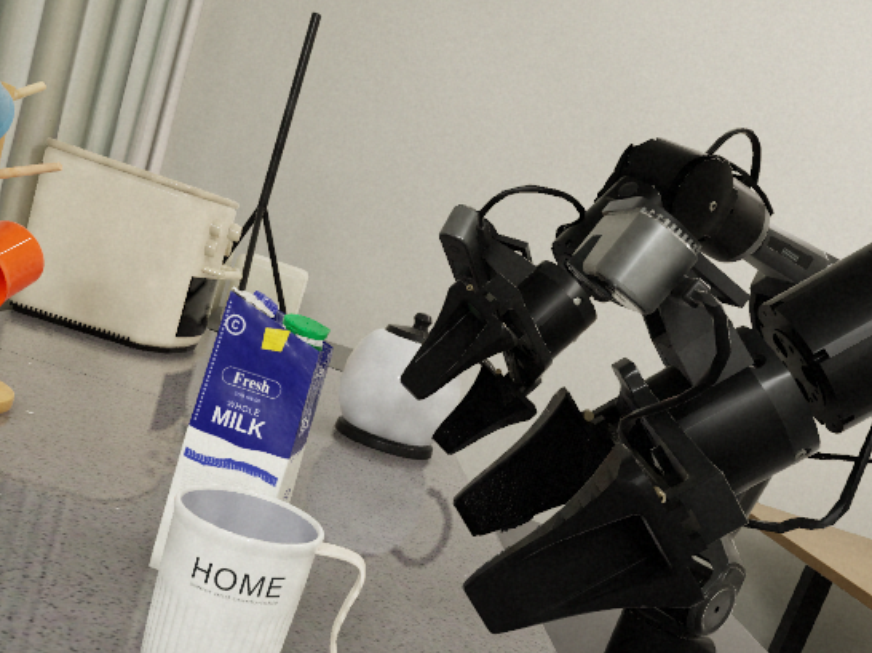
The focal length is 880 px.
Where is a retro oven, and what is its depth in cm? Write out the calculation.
Pixel: (112, 229)
Edge pixels: (28, 223), (218, 282)
Apparent size = √((218 - 28)² + (282 - 223)²) = 199 px
Real size ≈ 29.1 cm
Distance from the camera = focal length × real size / apparent size = 880 × 29.1 / 199 = 128.7 cm
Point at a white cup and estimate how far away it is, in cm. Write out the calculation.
Pixel: (237, 594)
Edge pixels: (156, 580), (342, 622)
Apparent size = √((342 - 156)² + (622 - 580)²) = 191 px
Real size ≈ 10.2 cm
Distance from the camera = focal length × real size / apparent size = 880 × 10.2 / 191 = 47.0 cm
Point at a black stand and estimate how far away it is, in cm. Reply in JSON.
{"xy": [262, 214], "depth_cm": 162.5}
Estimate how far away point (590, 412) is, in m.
0.40
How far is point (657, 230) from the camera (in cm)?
27.8
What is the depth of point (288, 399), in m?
0.58
